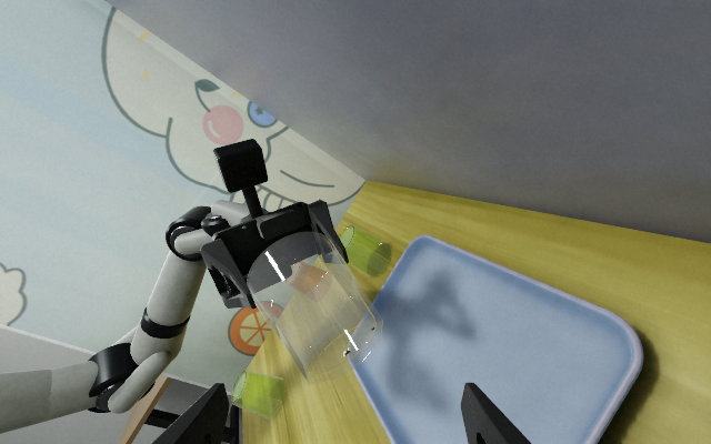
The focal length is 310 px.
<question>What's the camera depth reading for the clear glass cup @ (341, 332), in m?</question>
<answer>About 0.192 m from the camera.</answer>
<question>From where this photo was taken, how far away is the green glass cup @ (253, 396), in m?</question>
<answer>I'd estimate 0.549 m.</answer>
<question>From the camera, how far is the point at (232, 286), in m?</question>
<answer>The point at (232, 286) sits about 0.286 m away.</answer>
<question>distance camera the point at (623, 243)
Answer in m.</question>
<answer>Maybe 0.258 m.</answer>
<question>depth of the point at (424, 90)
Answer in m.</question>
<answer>The point at (424, 90) sits about 0.241 m away.</answer>
